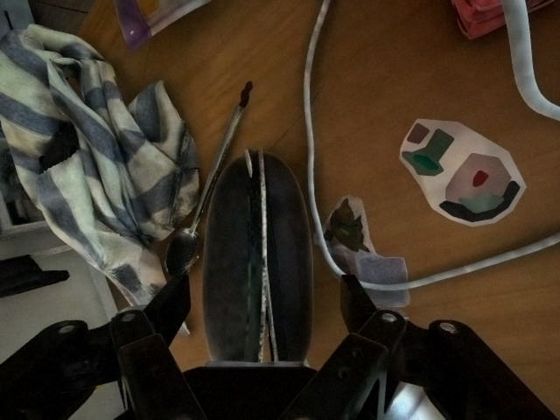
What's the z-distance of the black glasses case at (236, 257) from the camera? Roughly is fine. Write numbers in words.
thirteen centimetres

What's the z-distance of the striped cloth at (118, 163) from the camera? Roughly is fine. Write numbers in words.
twenty-three centimetres

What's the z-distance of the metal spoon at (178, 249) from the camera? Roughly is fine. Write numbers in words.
twenty-five centimetres

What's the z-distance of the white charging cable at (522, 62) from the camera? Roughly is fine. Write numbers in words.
six centimetres

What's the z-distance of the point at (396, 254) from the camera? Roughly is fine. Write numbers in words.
sixteen centimetres

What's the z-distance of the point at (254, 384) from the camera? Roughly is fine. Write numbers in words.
seven centimetres

